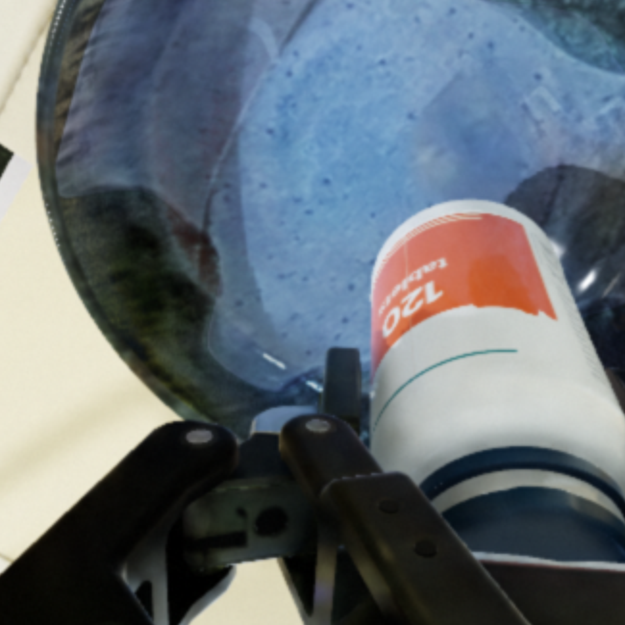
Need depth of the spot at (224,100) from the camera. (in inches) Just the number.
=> 8.9
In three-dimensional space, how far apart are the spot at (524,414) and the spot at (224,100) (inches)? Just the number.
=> 5.7
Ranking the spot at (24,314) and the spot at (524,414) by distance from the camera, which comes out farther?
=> spot at (24,314)
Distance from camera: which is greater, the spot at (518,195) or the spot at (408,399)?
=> spot at (518,195)
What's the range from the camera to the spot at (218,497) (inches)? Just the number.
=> 4.4
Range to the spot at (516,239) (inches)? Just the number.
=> 6.9
